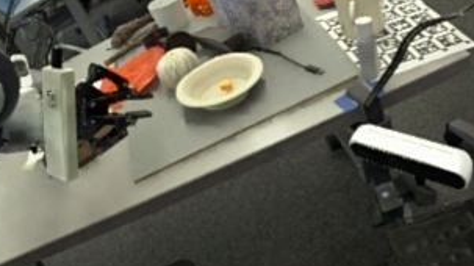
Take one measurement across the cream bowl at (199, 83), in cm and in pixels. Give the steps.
Physical size ≈ 15.5 cm
Edge pixels: (181, 103), (262, 62)
Size in the image = √((262 - 181)² + (103 - 62)²) = 91 px
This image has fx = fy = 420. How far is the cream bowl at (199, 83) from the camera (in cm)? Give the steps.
Distance from the camera = focal length · physical size / size in the image = 420 · 15.5 / 91 = 71.5 cm
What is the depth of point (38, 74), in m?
0.679
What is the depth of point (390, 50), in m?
0.659
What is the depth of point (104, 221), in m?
0.641
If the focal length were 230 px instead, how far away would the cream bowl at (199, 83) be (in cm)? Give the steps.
Distance from the camera = focal length · physical size / size in the image = 230 · 15.5 / 91 = 39.2 cm
